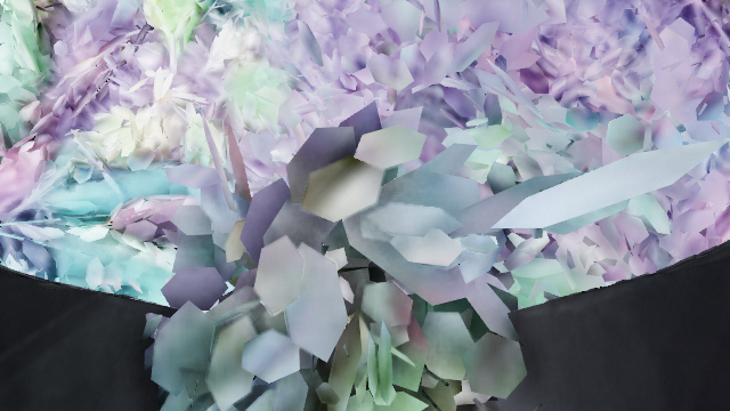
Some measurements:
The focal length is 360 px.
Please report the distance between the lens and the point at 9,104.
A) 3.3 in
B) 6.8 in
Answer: B) 6.8 in
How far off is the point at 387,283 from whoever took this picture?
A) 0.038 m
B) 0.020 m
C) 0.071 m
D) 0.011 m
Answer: C) 0.071 m
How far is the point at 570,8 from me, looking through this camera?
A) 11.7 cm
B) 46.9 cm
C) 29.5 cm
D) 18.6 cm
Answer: D) 18.6 cm
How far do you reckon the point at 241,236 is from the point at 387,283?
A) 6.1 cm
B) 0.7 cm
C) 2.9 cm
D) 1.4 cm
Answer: C) 2.9 cm
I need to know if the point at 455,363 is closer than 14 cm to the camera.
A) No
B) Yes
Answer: B) Yes
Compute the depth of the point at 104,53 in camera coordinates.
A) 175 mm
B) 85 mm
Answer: A) 175 mm
